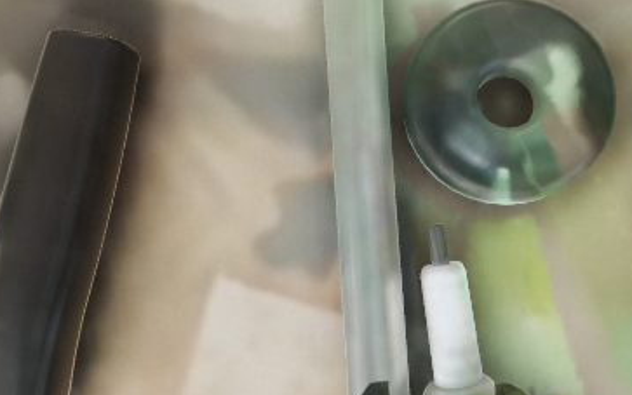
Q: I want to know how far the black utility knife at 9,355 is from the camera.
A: Relative to the camera, the black utility knife at 9,355 sits at a depth of 0.130 m.
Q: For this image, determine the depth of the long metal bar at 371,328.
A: The depth of the long metal bar at 371,328 is 0.122 m.
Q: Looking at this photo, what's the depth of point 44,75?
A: The camera sees point 44,75 at a depth of 0.132 m.
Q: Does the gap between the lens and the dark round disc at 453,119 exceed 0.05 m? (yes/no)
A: yes
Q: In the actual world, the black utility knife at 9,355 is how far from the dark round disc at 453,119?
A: The distance separating the black utility knife at 9,355 and the dark round disc at 453,119 is roughly 0.102 m.
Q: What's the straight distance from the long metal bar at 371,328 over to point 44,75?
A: The segment joining the long metal bar at 371,328 and point 44,75 has a length of 0.088 m.
